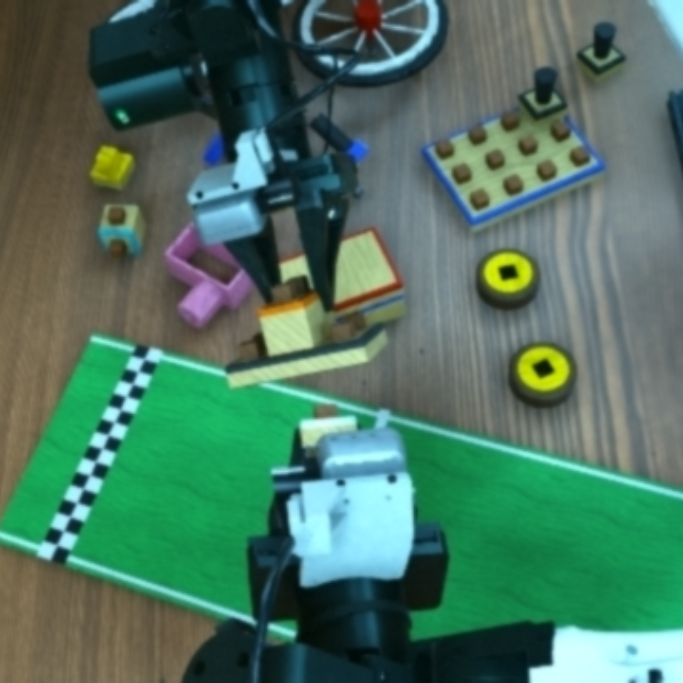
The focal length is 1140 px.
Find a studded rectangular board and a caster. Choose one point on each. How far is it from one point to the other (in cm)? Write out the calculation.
Studded rectangular board: at (513, 183), depth ≈ 97.6 cm
Caster: at (530, 389), depth ≈ 88.3 cm
Difference across the image ≈ 17.3 cm
Depth difference = 97.6 - 88.3 = 9.3 cm
Total distance = √(difference across the image² + depth difference²) = √(17.3² + 9.3²) = 19.6 cm
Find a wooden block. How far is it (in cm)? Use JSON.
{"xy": [289, 331], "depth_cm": 72.9}
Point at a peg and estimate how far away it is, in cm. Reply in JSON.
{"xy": [598, 54], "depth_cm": 103.8}
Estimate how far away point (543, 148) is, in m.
1.00
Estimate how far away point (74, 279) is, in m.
1.04
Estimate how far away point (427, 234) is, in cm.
99.7
